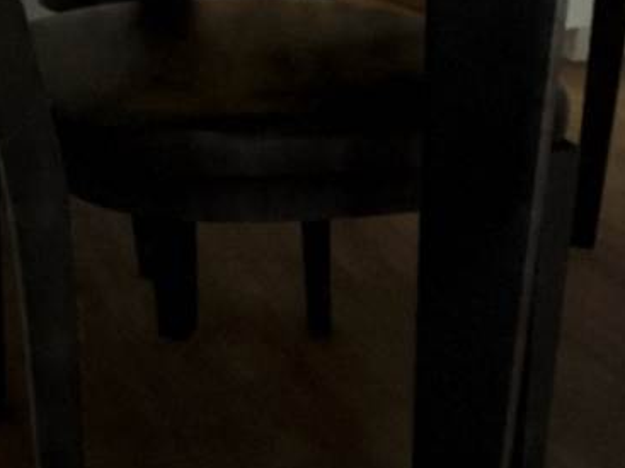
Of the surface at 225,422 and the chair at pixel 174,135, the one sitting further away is the surface at 225,422.
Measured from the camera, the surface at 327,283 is 114.8cm away.
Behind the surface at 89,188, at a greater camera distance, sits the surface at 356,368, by 45.1cm.
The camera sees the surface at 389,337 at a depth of 117.3cm.
